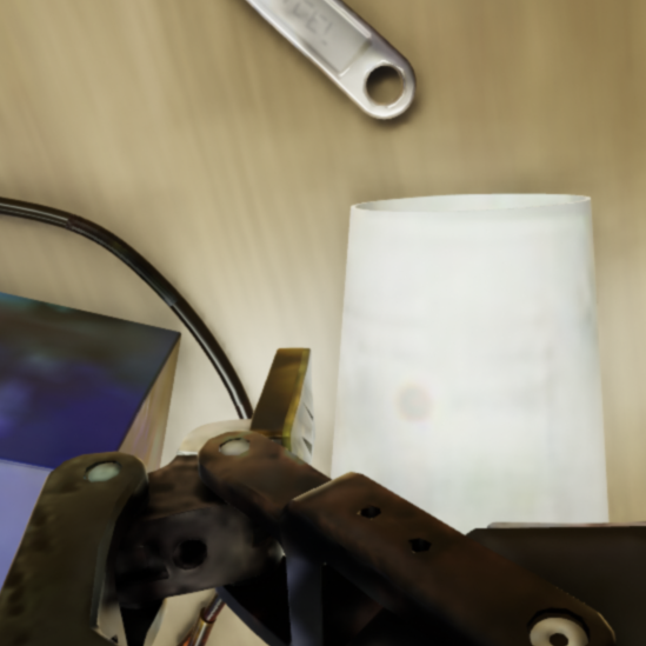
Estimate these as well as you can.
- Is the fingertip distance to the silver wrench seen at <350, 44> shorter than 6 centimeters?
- Nope.
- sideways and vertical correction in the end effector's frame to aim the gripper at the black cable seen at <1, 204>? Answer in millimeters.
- 131 millimeters to the left and 23 millimeters up.
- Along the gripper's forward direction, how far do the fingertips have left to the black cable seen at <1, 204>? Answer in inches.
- 2.1 inches.
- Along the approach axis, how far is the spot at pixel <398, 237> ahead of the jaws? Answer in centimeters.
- 0.6 centimeters.
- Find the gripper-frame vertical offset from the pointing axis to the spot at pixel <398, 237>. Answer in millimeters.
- 27 millimeters up.
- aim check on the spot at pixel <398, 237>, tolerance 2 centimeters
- Nope.
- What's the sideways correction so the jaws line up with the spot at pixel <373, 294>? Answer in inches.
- 1.1 inches to the left.
